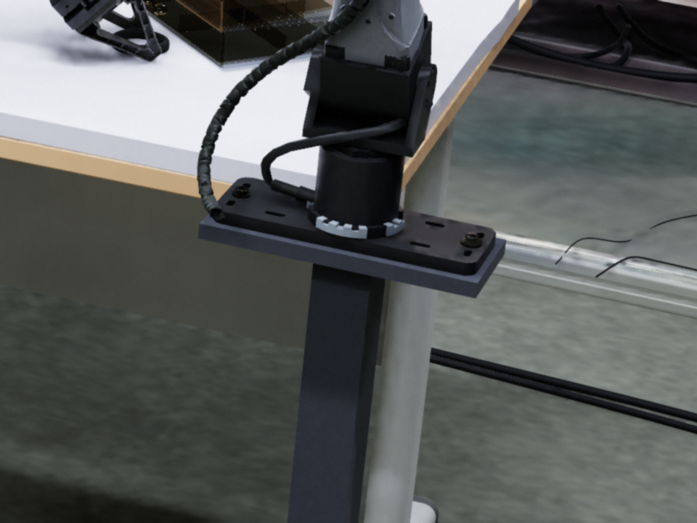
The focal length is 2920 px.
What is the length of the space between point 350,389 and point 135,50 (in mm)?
421

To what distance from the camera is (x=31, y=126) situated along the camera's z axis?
7.569 feet

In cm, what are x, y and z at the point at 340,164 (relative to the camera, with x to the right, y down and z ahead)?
(-0.6, -6.9, 208.2)

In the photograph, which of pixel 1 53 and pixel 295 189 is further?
pixel 1 53

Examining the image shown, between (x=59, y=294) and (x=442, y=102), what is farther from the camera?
(x=59, y=294)

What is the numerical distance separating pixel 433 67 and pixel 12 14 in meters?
0.549

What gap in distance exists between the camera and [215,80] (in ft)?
7.919

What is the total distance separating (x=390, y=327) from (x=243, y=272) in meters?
0.163

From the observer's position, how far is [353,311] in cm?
213.2

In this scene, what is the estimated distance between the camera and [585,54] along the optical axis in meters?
4.195

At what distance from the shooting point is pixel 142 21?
2419mm

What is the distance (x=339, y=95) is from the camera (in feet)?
6.832

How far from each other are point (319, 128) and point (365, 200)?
6.1 cm

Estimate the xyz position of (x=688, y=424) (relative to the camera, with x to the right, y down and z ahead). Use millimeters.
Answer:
(375, 180, 3217)

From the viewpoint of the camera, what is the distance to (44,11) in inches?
99.29

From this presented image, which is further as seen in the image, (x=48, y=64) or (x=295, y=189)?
(x=48, y=64)

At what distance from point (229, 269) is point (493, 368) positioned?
0.575 meters

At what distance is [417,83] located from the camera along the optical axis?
6.823 feet

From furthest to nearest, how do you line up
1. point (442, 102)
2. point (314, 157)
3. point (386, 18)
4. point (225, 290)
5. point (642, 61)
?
1. point (642, 61)
2. point (225, 290)
3. point (442, 102)
4. point (314, 157)
5. point (386, 18)

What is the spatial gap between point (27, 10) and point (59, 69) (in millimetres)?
137

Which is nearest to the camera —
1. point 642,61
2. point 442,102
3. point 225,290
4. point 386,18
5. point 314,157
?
point 386,18

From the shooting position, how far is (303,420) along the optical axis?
2.179 m

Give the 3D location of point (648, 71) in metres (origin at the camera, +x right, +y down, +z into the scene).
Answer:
(0.428, -0.270, 4.161)
